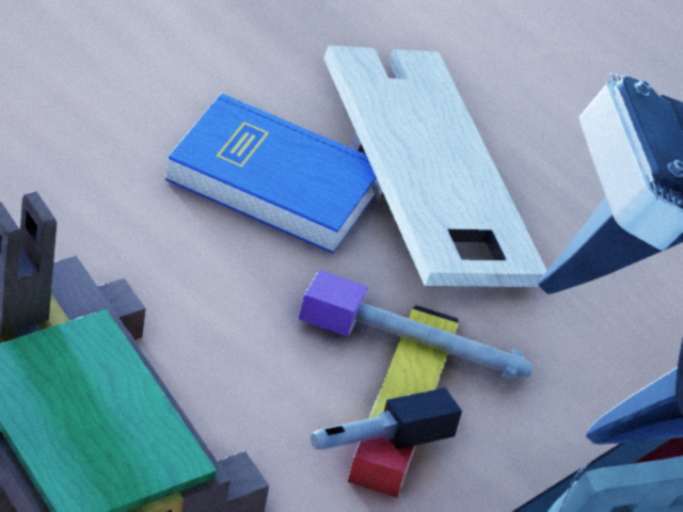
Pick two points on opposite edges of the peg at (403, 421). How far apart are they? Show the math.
Actual span ≈ 7.9 cm
Endpoints: (310, 442), (460, 409)
Span in pixels = √((460 − 310)² + (442 − 409)²) = 154 px
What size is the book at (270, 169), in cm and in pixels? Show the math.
Actual span ≈ 10.7 cm
Endpoints: (188, 133), (363, 210)
Span in pixels = √((363 − 188)² + (210 − 133)²) = 191 px
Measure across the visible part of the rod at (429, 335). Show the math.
Actual span ≈ 12.5 cm
Endpoints: (305, 293), (532, 371)
Span in pixels = √((532 − 305)² + (371 − 293)²) = 240 px
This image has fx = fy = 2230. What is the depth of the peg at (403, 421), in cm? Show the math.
Distance = focal length × actual span ÷ span in pixels = 2230 × 7.9 ÷ 154 = 114.4 cm
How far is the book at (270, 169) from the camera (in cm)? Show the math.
Distance = focal length × actual span ÷ span in pixels = 2230 × 10.7 ÷ 191 = 124.9 cm
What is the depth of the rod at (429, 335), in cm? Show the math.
Distance = focal length × actual span ÷ span in pixels = 2230 × 12.5 ÷ 240 = 116.1 cm
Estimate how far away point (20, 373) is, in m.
1.059
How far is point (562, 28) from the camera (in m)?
1.388
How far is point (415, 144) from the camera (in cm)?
125.1
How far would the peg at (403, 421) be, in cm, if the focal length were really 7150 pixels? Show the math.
Distance = focal length × actual span ÷ span in pixels = 7150 × 7.9 ÷ 154 = 366.8 cm
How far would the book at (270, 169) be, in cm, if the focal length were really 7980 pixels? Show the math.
Distance = focal length × actual span ÷ span in pixels = 7980 × 10.7 ÷ 191 = 447.0 cm
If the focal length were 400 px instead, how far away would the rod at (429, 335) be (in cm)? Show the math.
Distance = focal length × actual span ÷ span in pixels = 400 × 12.5 ÷ 240 = 20.8 cm
